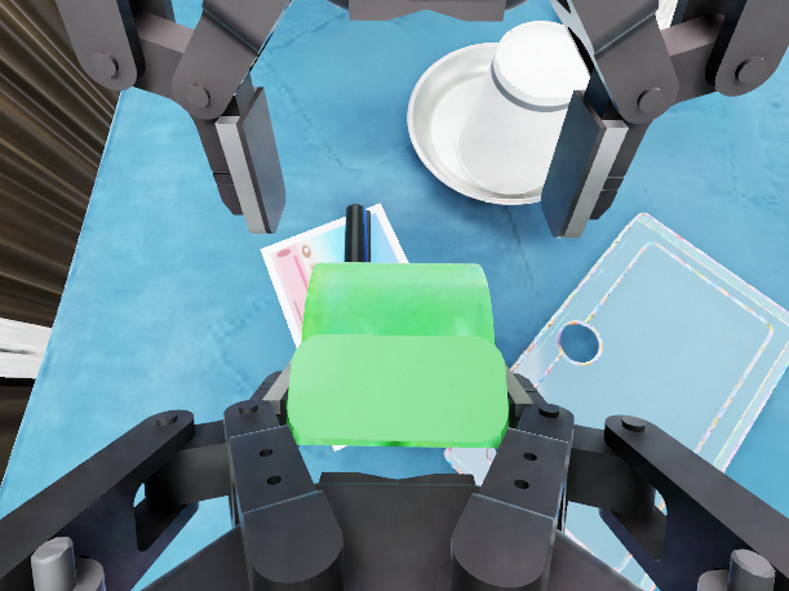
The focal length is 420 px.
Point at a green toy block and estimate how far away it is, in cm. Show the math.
Location: (429, 370)
Edges: (293, 353), (502, 356)
Apparent size = √((502 − 293)² + (356 − 353)²) = 209 px
Real size ≈ 5.8 cm
Depth = focal length × real size ÷ apparent size = 420 × 5.8 ÷ 209 = 11.7 cm
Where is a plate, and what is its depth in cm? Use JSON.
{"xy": [434, 132], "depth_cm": 31.0}
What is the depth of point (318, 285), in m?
0.141
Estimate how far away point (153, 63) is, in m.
0.094
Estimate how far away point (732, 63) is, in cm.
8.7
